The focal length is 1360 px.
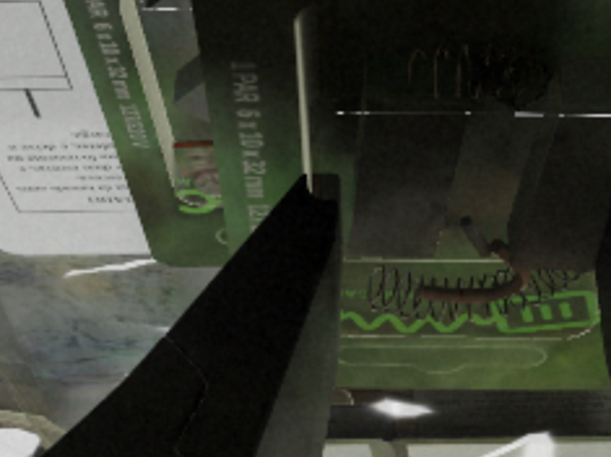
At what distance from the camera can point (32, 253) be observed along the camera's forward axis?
0.821ft

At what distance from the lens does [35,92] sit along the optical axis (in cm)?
20.5

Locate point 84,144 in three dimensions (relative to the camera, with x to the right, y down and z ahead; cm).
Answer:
(-3.5, -1.3, 21.6)

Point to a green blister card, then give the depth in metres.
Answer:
(471, 227), 0.144 metres

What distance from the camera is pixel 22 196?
23.1 cm

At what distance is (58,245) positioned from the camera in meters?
0.247

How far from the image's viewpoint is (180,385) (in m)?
0.104

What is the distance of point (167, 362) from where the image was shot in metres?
0.107

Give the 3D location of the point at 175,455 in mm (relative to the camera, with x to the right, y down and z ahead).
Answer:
(-9, 16, 96)

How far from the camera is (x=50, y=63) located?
19.8 centimetres

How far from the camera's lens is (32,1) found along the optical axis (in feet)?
0.613

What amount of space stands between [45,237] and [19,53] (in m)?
0.055
